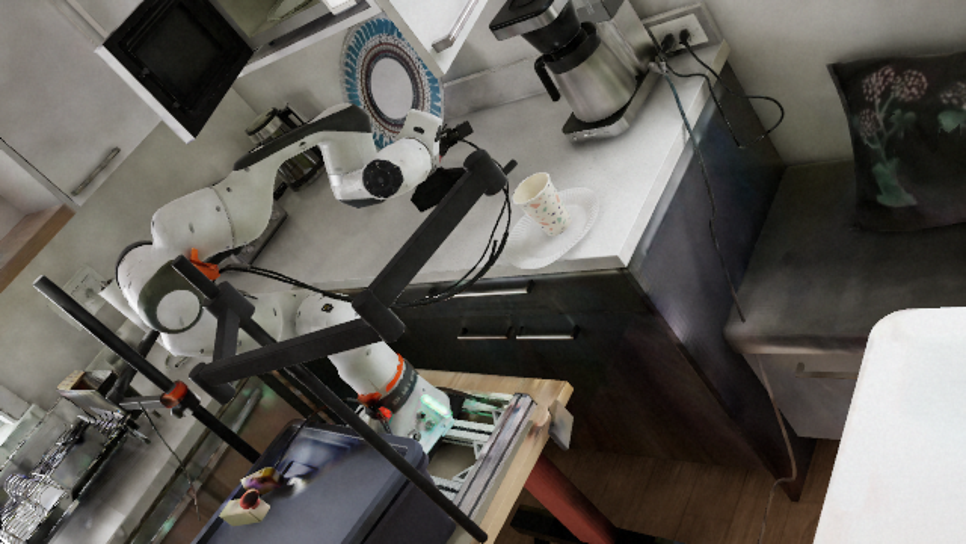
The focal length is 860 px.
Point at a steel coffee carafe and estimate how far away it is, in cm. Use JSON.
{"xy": [601, 86], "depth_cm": 185.6}
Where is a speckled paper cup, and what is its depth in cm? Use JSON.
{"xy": [547, 201], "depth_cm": 170.8}
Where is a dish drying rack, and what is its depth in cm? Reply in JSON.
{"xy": [67, 473], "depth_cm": 209.7}
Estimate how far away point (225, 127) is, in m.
2.985
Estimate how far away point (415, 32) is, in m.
1.261
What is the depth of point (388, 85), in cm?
245.3
